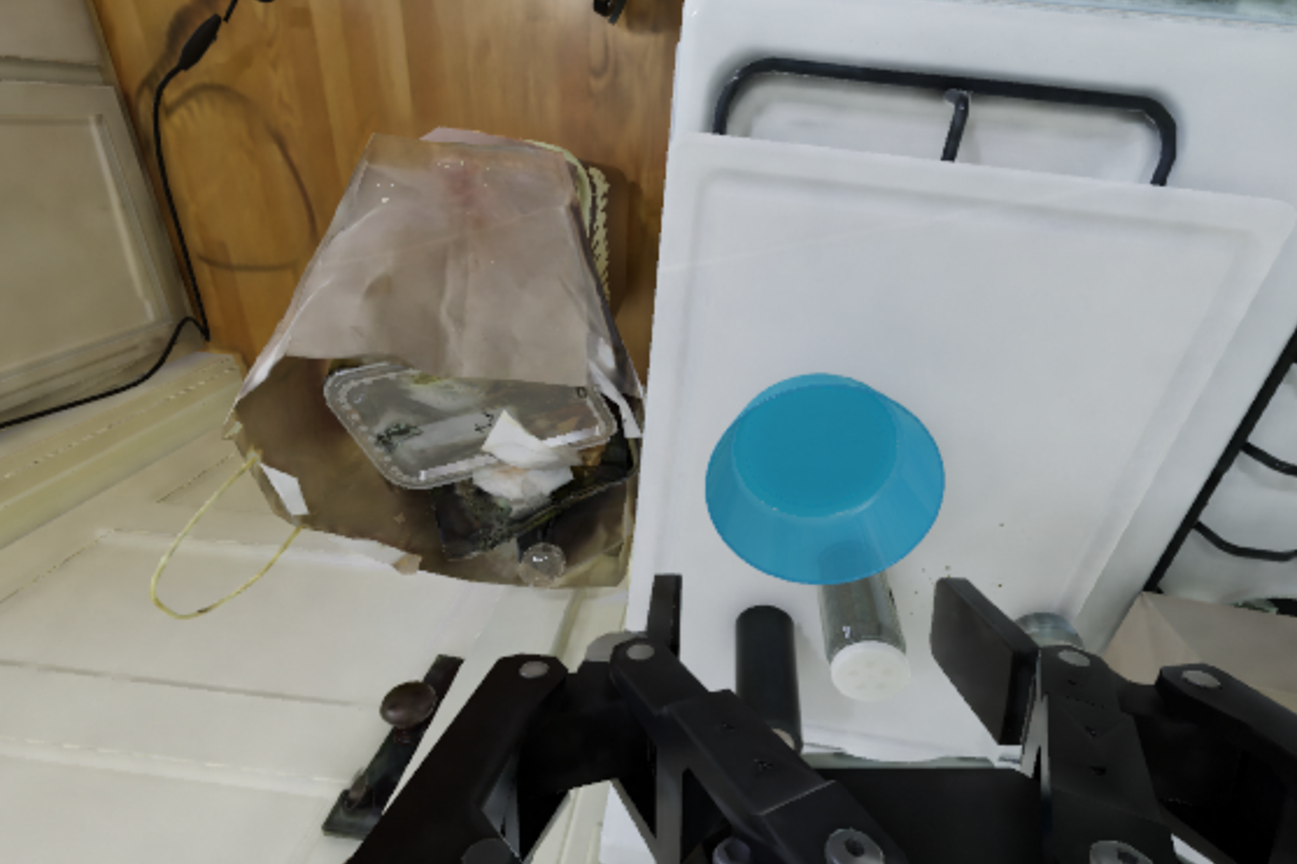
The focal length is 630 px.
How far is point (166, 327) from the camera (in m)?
1.338
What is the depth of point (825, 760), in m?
0.093
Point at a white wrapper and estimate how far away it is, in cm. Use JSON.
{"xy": [522, 452], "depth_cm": 59.4}
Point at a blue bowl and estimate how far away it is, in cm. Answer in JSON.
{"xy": [809, 462], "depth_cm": 36.8}
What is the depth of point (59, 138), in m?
1.107
